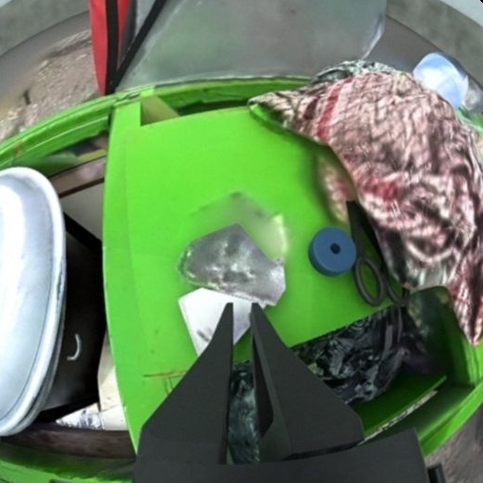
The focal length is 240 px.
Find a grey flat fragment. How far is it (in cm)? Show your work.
Position in the image: (219, 254)
Opposite edges: (186, 245), (283, 272)
Size in pixels = √((283 - 186)² + (272 - 245)²) = 101 px
Actual size ≈ 6.2 cm
Depth = focal length × actual size / size in pixels = 240 × 6.2 / 101 = 14.7 cm
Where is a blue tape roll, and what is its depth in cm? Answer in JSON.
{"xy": [327, 259], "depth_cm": 14.0}
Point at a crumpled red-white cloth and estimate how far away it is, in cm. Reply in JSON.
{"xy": [446, 198], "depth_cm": 10.8}
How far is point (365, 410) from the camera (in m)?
0.176
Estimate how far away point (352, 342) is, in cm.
19.5
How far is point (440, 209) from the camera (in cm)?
11.2
